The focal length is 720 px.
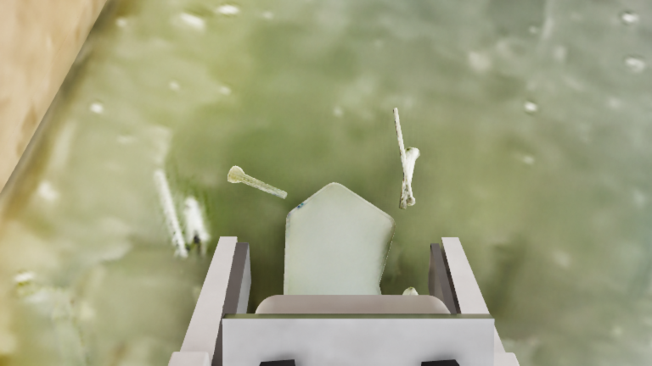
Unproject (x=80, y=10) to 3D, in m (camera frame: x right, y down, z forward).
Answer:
(-0.066, -0.047, 0.193)

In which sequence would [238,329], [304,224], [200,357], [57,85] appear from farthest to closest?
[57,85], [304,224], [200,357], [238,329]

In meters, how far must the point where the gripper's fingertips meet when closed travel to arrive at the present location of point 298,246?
0.013

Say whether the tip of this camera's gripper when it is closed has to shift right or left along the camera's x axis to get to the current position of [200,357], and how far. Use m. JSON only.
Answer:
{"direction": "left", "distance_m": 0.026}

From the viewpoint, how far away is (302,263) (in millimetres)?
169

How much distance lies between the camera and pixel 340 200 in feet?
0.562

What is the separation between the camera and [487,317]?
0.235 feet

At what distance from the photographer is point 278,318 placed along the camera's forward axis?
0.233 ft

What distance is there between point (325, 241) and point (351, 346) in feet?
0.323

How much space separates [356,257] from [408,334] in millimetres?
97

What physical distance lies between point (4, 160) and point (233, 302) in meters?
0.082

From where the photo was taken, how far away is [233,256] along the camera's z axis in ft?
0.550

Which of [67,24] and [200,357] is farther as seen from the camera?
[67,24]

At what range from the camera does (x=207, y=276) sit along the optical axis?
0.526 ft

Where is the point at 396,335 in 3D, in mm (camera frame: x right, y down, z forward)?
(7, 15, 71)

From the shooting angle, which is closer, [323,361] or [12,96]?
[323,361]

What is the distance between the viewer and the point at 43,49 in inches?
7.24

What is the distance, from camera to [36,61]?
0.183 meters

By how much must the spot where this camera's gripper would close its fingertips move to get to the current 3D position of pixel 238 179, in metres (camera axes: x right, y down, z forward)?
(-0.025, -0.021, 0.004)

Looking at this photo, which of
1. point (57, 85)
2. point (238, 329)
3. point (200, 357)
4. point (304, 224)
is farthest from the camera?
point (57, 85)

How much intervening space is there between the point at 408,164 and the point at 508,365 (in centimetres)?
6.9

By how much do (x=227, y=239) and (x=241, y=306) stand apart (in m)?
0.021

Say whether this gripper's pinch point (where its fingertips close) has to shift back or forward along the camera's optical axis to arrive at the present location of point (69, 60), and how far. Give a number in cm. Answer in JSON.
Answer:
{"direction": "forward", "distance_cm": 2.4}

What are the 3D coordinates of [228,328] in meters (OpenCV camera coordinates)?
(-0.010, 0.014, 0.071)

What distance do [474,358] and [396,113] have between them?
0.394 feet

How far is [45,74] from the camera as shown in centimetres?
19.0
